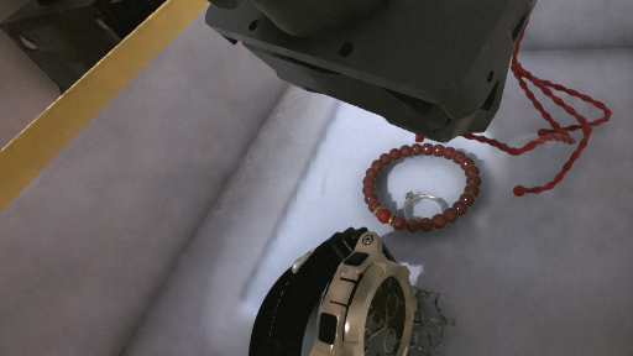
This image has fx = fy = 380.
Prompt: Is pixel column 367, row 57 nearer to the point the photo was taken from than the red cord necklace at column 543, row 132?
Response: Yes

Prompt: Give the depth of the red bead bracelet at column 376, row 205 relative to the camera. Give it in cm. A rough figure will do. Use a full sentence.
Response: From where the picture was taken, the red bead bracelet at column 376, row 205 is about 20 centimetres away.

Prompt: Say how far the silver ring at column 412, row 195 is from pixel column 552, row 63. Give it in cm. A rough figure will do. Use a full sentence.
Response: Pixel column 552, row 63 lies at a distance from the silver ring at column 412, row 195 of about 14 centimetres.

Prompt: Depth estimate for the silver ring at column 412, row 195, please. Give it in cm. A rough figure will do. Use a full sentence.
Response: Seen from the camera, the silver ring at column 412, row 195 lies at a depth of 21 centimetres.

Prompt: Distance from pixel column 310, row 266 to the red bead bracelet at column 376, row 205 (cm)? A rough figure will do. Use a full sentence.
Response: A straight line from the red bead bracelet at column 376, row 205 to pixel column 310, row 266 would be 5 centimetres long.

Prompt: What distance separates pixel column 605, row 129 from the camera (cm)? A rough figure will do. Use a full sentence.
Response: Measured from the camera, pixel column 605, row 129 is 20 centimetres away.

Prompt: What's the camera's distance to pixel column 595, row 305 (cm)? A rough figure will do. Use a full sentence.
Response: The camera is separated from pixel column 595, row 305 by 15 centimetres.

